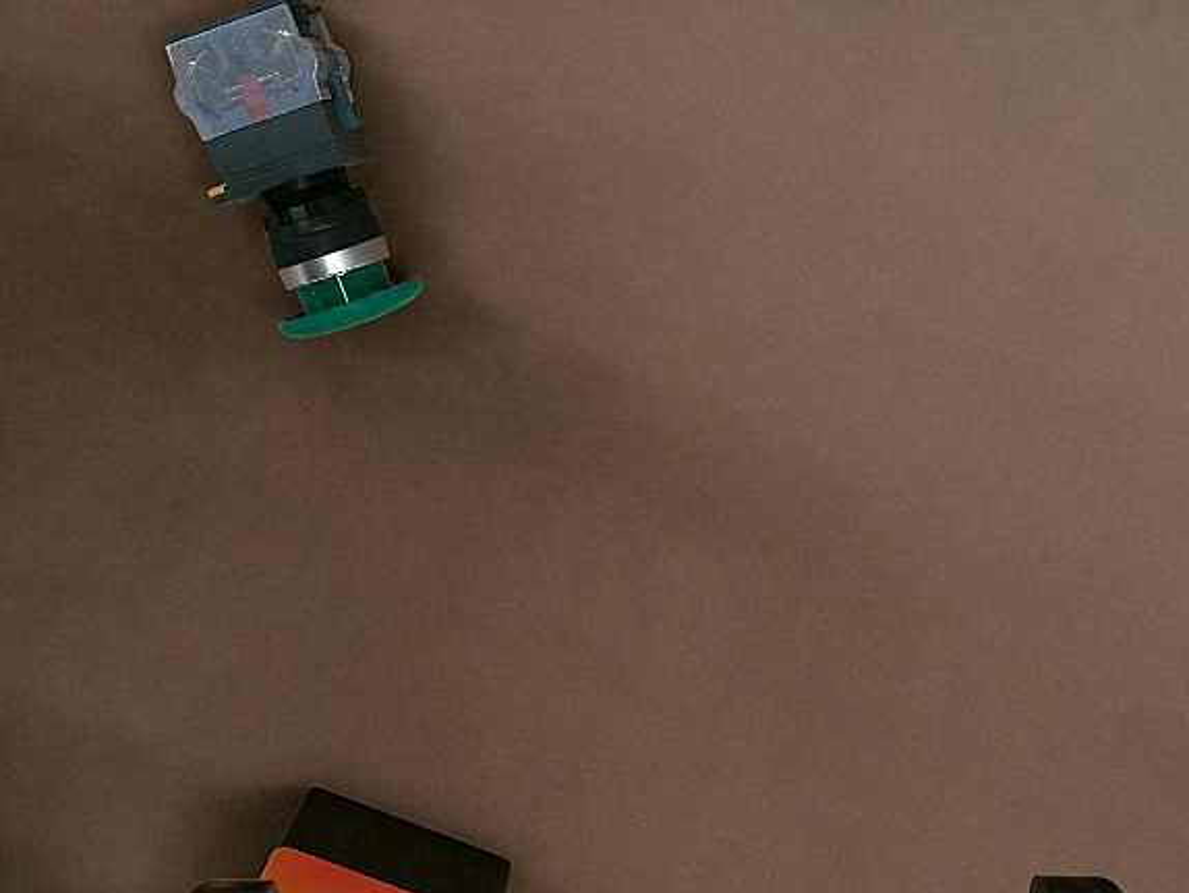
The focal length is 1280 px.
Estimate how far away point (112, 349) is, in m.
0.364
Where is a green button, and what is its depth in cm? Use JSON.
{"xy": [278, 108], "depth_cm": 31.1}
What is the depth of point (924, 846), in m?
0.416
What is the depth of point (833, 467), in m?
0.372
